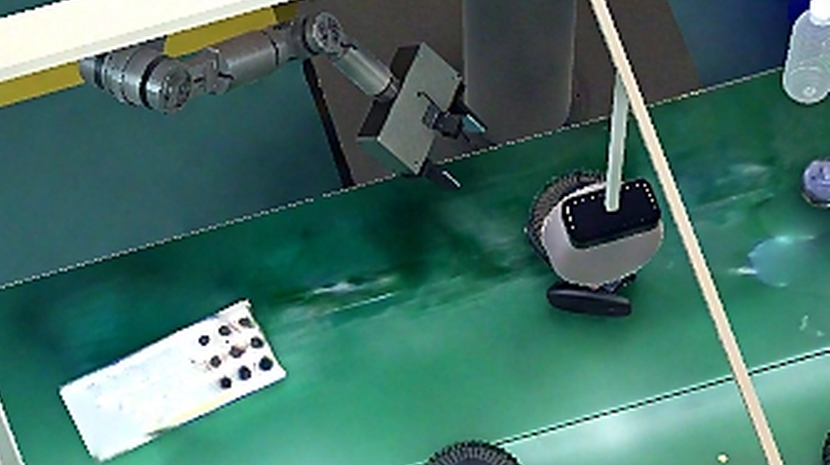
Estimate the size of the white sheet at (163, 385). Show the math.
Actual size ≈ 28.2 cm
Edge pixels: (77, 426), (266, 338)
Apparent size = sqrt((266 - 77)^2 + (426 - 338)^2) = 208 px
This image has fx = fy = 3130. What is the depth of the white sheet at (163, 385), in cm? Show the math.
Depth = focal length * actual size / apparent size = 3130 * 28.2 / 208 = 424.4 cm
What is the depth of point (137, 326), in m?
4.258
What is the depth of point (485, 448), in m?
4.073
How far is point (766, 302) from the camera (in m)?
4.159
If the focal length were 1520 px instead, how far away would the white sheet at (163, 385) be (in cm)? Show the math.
Depth = focal length * actual size / apparent size = 1520 * 28.2 / 208 = 206.1 cm
